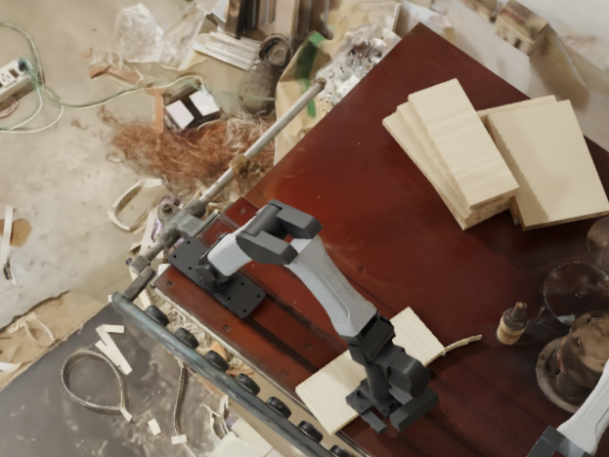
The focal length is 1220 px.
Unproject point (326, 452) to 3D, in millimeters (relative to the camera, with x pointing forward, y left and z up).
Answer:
(2261, -40, -417)

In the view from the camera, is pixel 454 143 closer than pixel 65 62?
Yes

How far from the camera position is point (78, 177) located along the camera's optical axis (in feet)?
11.75

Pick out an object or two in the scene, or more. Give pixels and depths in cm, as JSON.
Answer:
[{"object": "dark grey floor board", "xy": [96, 454], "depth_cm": 317.0}, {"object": "clear plastic bag", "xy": [140, 44], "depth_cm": 378.0}, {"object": "cream plank", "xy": [463, 131], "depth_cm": 243.4}]

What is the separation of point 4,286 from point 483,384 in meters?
1.60

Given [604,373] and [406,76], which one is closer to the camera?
[604,373]

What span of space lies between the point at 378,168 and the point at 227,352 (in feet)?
3.27

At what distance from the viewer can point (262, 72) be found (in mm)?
3713

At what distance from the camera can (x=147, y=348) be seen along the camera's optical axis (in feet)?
10.90

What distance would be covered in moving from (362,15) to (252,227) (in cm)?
155.1

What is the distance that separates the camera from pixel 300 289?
2.39m

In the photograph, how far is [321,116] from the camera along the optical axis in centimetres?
309.1

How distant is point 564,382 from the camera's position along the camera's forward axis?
2265 millimetres

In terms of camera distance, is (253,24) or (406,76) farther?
(253,24)

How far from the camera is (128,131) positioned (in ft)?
12.00

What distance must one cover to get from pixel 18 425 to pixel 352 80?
1.25 meters

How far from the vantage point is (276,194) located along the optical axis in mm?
2489

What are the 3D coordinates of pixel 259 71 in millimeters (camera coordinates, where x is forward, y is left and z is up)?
(3715, 136, 476)
